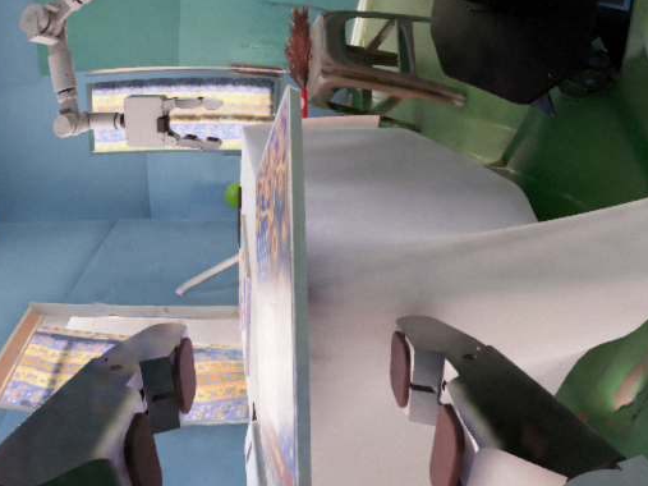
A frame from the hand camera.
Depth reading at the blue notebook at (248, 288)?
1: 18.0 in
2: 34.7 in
1
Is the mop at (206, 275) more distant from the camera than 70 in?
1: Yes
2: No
2
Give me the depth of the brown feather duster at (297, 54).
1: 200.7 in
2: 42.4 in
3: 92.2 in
2
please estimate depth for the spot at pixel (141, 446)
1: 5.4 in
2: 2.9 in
2
